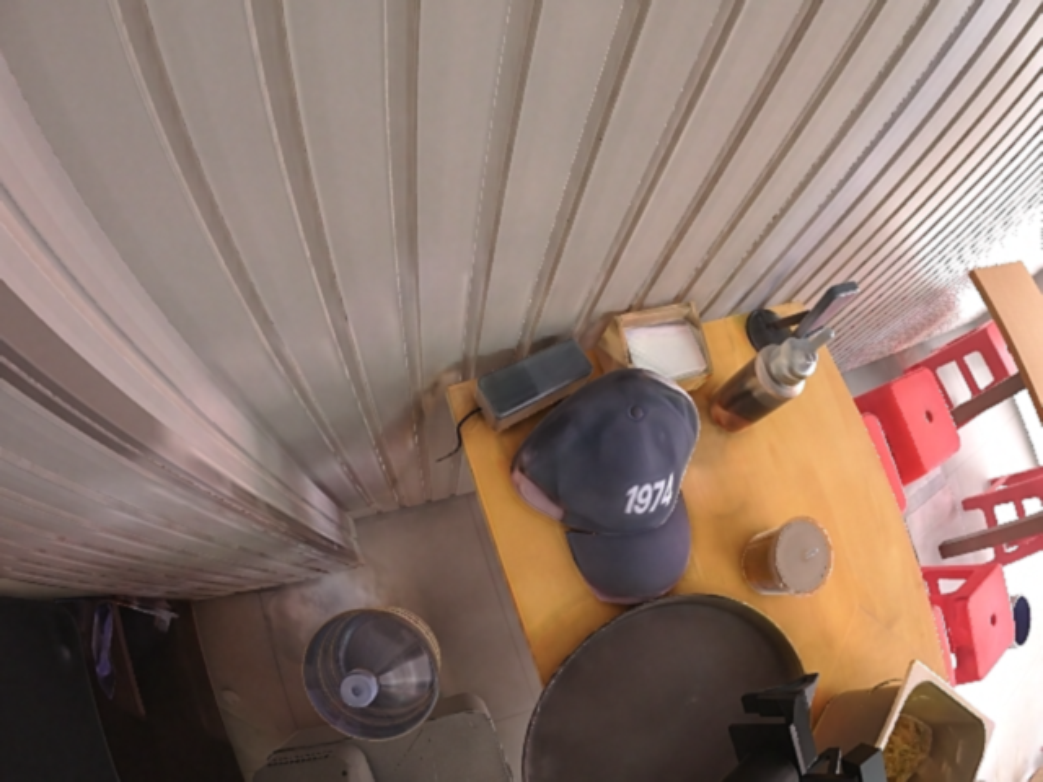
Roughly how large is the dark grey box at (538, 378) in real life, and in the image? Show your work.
Real size ≈ 13.5 cm
Edge pixels: (480, 408), (586, 355)
Size in the image = √((586 - 480)² + (408 - 355)²) = 119 px
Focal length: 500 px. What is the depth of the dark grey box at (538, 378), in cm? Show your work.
Distance = focal length × real size / size in the image = 500 × 13.5 / 119 = 56.7 cm
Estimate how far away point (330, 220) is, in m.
0.31
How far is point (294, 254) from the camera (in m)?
0.33
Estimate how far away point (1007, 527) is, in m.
1.11
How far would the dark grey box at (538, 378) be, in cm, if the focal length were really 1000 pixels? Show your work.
Distance = focal length × real size / size in the image = 1000 × 13.5 / 119 = 113.4 cm
